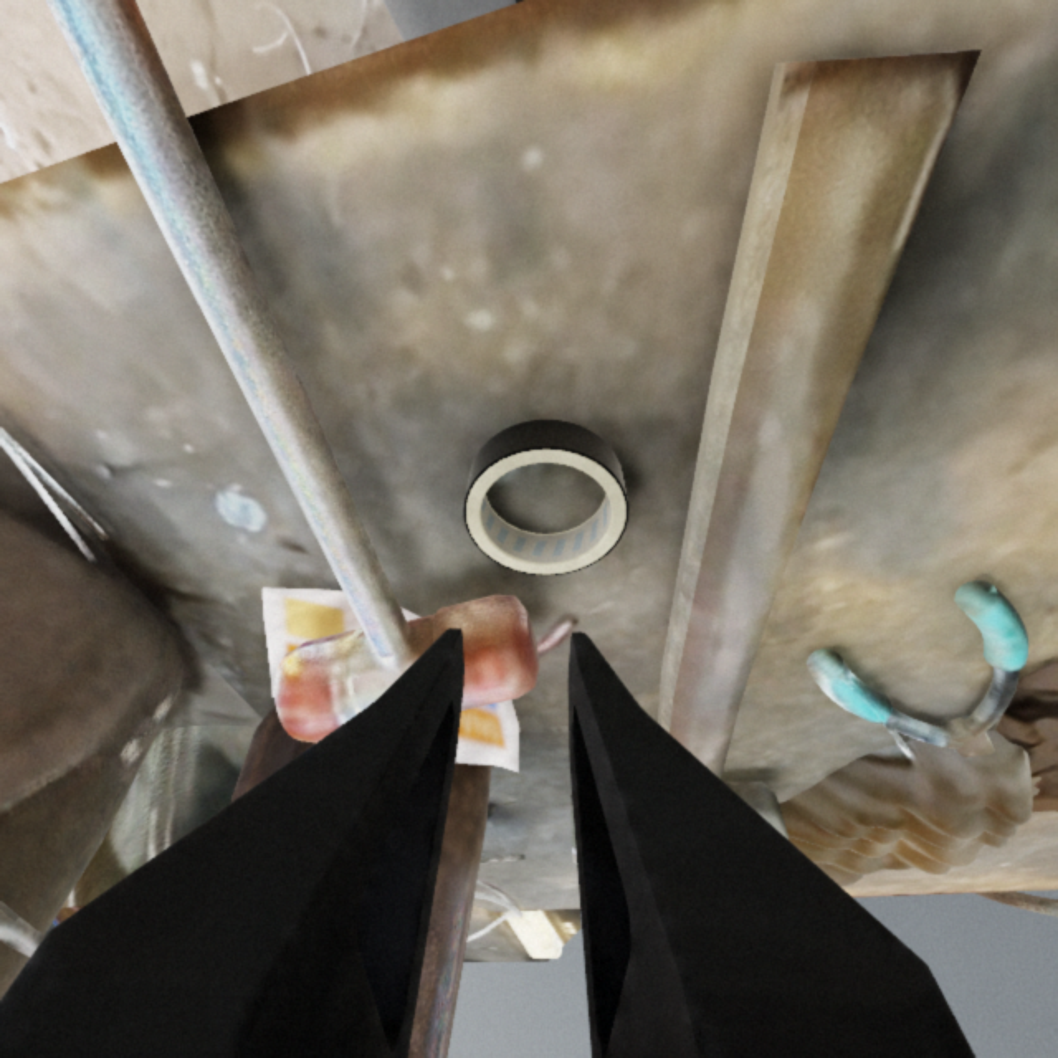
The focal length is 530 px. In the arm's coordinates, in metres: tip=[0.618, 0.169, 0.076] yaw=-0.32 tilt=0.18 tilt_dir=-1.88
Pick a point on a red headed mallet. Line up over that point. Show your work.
Red headed mallet: pixel (123, 63)
Going straight down, the gripper lands at: (524, 485)
Error right in the picture ≈ -0.068 m
Error up in the picture ≈ 0.095 m
Picture right, in the arm's axes = (cos(yaw), sin(yaw)) = (cos(-0.32), sin(-0.32)) = (0.949, -0.315)
Picture up, in the arm's axes = (-sin(yaw), cos(yaw)) = (0.315, 0.949)
Move = error right × picture right + error up × picture up = -0.068 × (0.949, -0.315) + 0.095 × (0.315, 0.949) = (-0.035, 0.112) m
Goal = tip + move = (0.618, 0.169) + (-0.035, 0.112) = (0.583, 0.281) m
Distance to move = √((-0.035)² + 0.112²) = 0.117 m
Lined up before the move (within 0.02 m)? 0.117 ≥ 0.02, so no
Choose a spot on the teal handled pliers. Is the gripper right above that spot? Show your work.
Teal handled pliers: pixel (1014, 643)
Going straight down, the gripper lands at: (524, 485)
Error right in the picture ≈ 0.173 m
Error up in the picture ≈ -0.054 m
Picture right, in the arm's axes = (cos(yaw), sin(yaw)) = (cos(-0.32), sin(-0.32)) = (0.949, -0.315)
Picture up, in the arm's axes = (-sin(yaw), cos(yaw)) = (0.315, 0.949)
Move = error right × picture right + error up × picture up = 0.173 × (0.949, -0.315) + (-0.054) × (0.315, 0.949) = (0.147, -0.106) m
Goal = tip + move = (0.618, 0.169) + (0.147, -0.106) = (0.765, 0.063) m
Distance to move = √(0.147² + (-0.106)²) = 0.181 m
Lined up (within 0.02 m)? 0.181 ≥ 0.02, so no
